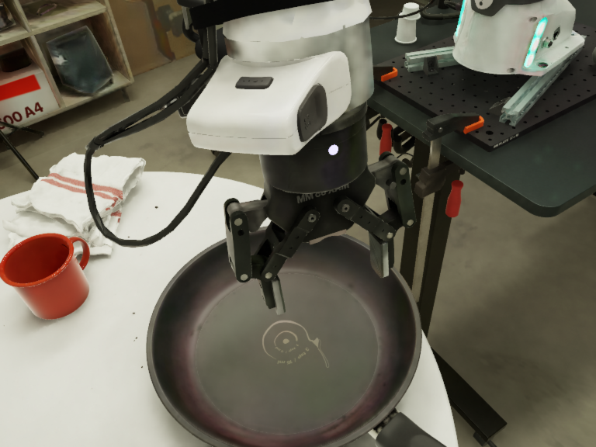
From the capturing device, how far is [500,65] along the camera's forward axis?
78.7 centimetres

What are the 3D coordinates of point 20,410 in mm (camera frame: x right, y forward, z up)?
(-320, 579, -216)

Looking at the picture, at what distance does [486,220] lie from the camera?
1.776m

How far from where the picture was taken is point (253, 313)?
64.7cm

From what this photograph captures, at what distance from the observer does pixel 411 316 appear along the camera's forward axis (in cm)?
57.7

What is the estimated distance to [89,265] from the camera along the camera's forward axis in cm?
73.6

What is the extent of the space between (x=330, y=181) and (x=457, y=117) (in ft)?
1.608

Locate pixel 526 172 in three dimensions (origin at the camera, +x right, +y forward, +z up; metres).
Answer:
(0.321, 0.703, 0.071)

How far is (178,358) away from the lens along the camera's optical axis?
1.943 ft

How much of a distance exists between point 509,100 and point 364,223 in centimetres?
52.1

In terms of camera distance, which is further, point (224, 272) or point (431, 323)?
point (431, 323)

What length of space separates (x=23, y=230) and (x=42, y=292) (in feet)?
0.584

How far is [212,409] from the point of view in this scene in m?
0.555

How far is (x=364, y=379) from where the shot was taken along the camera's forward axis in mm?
573

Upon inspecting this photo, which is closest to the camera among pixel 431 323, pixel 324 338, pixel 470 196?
pixel 324 338

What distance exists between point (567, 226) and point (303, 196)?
1.667 meters

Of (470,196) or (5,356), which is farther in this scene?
(470,196)
